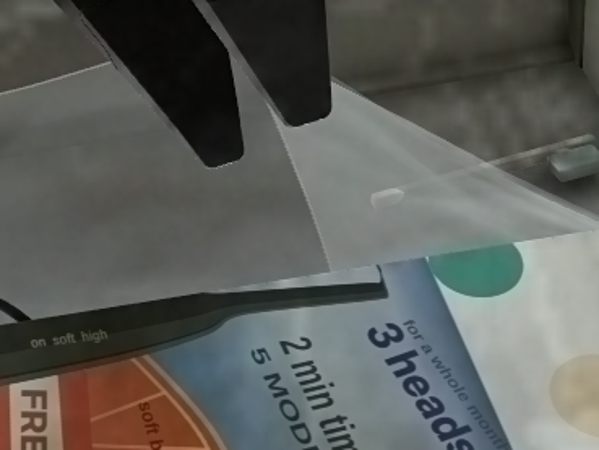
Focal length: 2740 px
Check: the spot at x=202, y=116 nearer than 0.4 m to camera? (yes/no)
no
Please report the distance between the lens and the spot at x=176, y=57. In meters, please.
0.718 m
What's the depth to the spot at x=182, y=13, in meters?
0.721 m
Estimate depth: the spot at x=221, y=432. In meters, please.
0.657 m
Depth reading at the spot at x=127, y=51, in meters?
0.716 m
